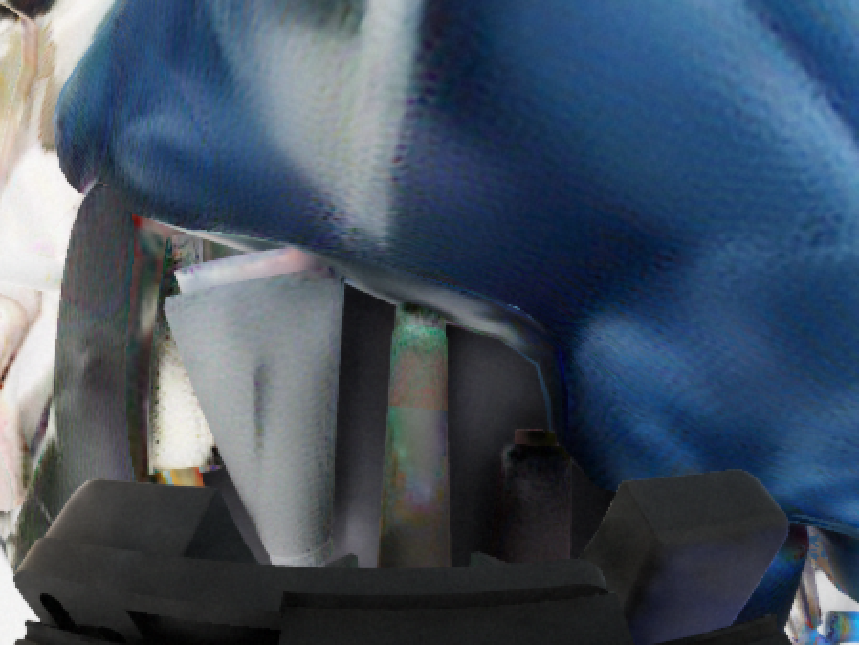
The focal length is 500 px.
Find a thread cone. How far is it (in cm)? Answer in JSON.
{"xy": [421, 460], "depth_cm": 16.1}
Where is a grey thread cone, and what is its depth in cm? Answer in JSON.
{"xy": [274, 322], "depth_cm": 13.9}
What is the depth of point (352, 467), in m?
0.186
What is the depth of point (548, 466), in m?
0.155
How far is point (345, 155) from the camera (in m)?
0.105
